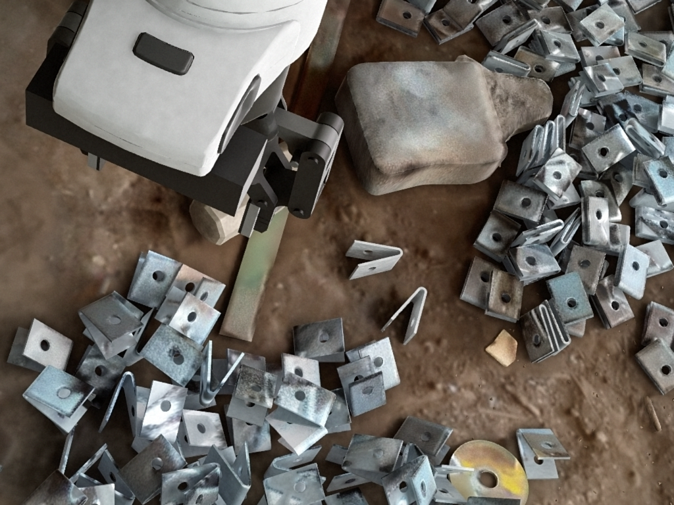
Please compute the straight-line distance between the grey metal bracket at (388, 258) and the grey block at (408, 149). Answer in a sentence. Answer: The segment joining the grey metal bracket at (388, 258) and the grey block at (408, 149) has a length of 10.0 cm.
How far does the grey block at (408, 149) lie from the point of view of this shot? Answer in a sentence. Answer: The photo places the grey block at (408, 149) at a depth of 104.8 cm.
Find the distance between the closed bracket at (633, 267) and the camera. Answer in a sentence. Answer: The closed bracket at (633, 267) lies at roughly 109.8 cm from the camera.
